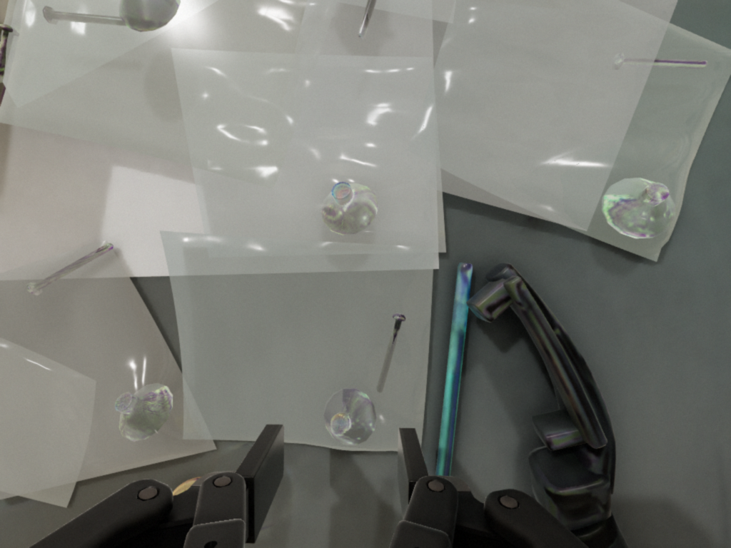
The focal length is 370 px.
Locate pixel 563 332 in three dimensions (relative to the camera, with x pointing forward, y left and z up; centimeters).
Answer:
(15.9, -8.5, -2.5)

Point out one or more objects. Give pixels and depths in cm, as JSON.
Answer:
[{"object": "clear bag", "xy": [648, 205], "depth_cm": 16.1}, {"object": "teal pen", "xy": [457, 343], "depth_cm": 18.0}]

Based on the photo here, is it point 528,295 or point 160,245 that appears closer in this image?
point 528,295

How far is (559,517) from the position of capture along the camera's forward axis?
6.39 inches

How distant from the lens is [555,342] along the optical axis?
150mm

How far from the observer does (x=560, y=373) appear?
0.150 meters

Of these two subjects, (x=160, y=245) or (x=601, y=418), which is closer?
(x=601, y=418)

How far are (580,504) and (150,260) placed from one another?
22.9cm

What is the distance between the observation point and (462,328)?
0.180 meters

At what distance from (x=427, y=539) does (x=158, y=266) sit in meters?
0.172

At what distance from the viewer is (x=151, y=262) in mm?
188

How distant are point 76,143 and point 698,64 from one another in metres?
0.301

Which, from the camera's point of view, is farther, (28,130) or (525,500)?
(28,130)

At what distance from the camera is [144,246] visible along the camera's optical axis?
0.615 feet

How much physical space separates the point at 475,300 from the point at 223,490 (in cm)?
11.6

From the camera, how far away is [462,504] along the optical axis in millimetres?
104

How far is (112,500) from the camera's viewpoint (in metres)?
0.093

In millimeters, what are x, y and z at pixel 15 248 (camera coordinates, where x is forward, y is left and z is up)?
(189, 179, 13)
